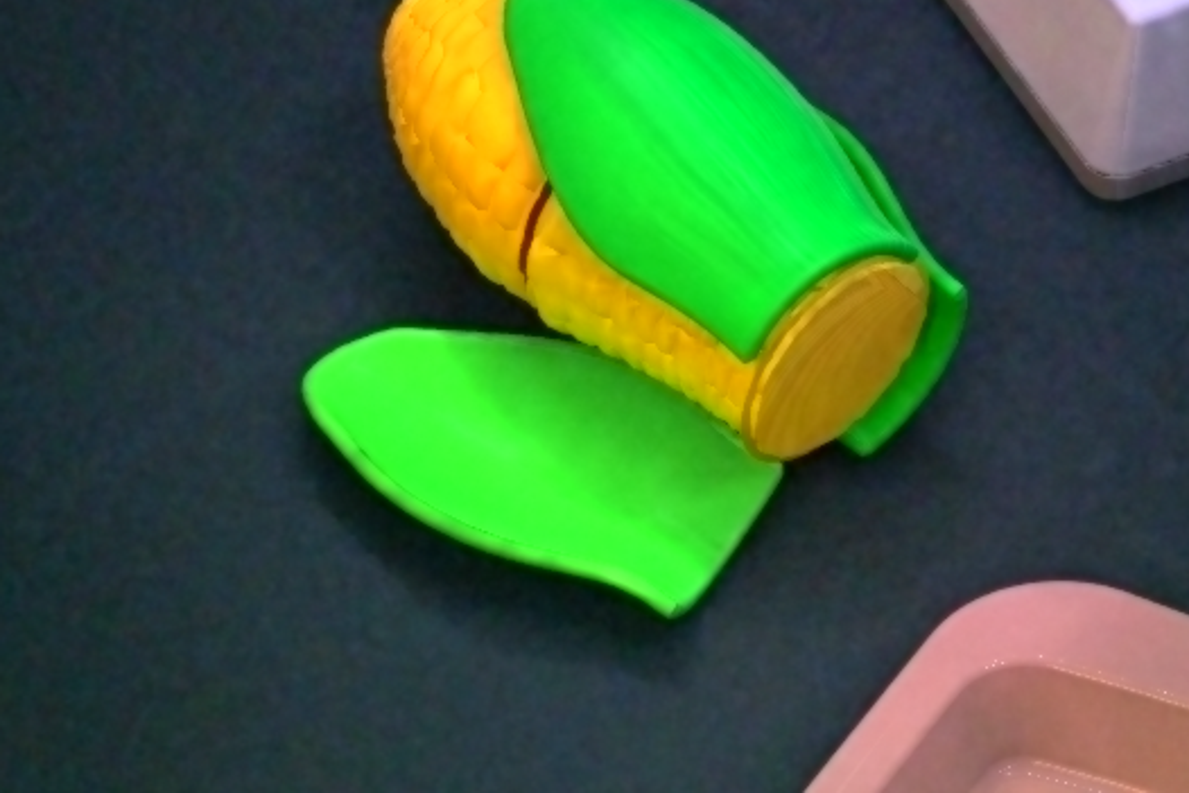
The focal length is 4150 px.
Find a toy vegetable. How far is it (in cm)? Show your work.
Pixel: (421, 432)
Opposite edges: (318, 360), (748, 532)
Size in pixels = √((748 - 318)² + (532 - 360)²) = 463 px
True size ≈ 5.6 cm
Distance = focal length × true size / size in pixels = 4150 × 5.6 / 463 = 50.2 cm
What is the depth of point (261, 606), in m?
0.480
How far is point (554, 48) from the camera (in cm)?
48.1
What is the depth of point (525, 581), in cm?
48.4
